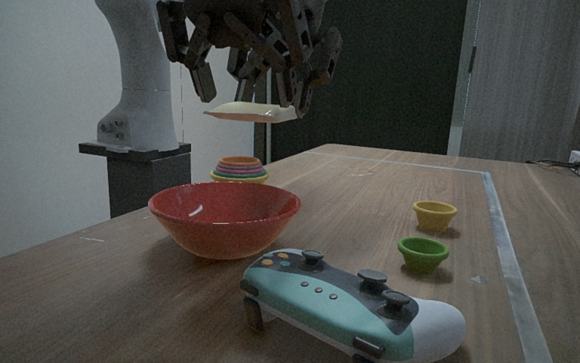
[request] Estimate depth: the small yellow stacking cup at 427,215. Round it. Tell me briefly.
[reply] The depth of the small yellow stacking cup at 427,215 is 0.51 m.
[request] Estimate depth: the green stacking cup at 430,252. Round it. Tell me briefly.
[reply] The depth of the green stacking cup at 430,252 is 0.42 m.
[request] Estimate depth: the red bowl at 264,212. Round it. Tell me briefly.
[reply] The depth of the red bowl at 264,212 is 0.49 m.
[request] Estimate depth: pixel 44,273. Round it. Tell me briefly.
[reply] The depth of pixel 44,273 is 0.37 m.
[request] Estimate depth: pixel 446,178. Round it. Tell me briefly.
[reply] The depth of pixel 446,178 is 0.85 m.
